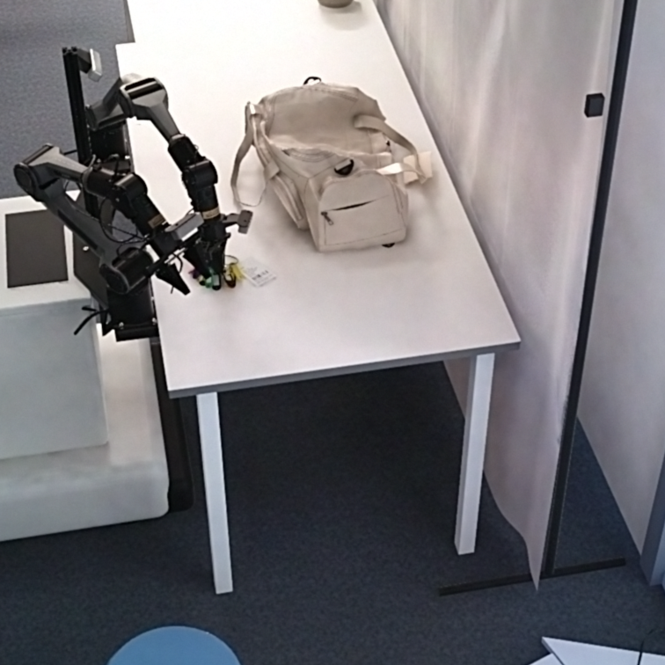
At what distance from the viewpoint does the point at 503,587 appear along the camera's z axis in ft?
11.087

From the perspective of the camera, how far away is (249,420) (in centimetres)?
378.6

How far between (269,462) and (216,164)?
817 mm

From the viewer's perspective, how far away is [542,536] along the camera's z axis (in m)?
3.190

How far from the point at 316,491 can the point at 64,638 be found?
736 millimetres

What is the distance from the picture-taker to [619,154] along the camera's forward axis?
320.3 cm

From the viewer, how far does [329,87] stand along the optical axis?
3335 millimetres

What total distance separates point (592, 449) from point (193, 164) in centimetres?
141.9

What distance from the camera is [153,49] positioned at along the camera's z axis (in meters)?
3.769

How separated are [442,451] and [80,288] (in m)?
1.137

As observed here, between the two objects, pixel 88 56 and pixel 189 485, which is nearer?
pixel 88 56

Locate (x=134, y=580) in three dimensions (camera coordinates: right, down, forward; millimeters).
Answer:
(-482, 604, 3395)

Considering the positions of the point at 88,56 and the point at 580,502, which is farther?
the point at 580,502

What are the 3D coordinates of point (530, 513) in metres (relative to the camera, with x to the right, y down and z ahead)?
(0.472, 0.430, 3.317)

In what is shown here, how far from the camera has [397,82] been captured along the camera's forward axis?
143.64 inches

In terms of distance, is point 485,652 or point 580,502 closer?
point 485,652

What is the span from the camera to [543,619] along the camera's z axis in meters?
3.310
